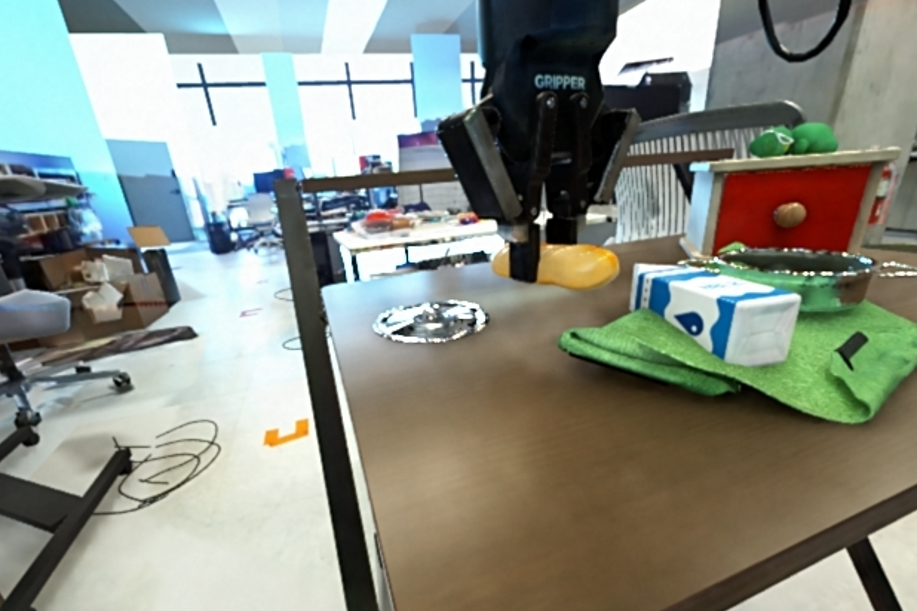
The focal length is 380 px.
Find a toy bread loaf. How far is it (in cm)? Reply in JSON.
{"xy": [585, 276], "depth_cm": 21.7}
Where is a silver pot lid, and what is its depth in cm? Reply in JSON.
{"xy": [436, 328], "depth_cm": 31.0}
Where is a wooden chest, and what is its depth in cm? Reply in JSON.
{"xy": [698, 215], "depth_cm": 48.5}
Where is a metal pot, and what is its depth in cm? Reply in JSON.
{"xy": [810, 270], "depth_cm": 32.6}
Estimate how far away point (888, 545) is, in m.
0.846
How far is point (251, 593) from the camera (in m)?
0.844
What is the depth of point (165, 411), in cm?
158.0
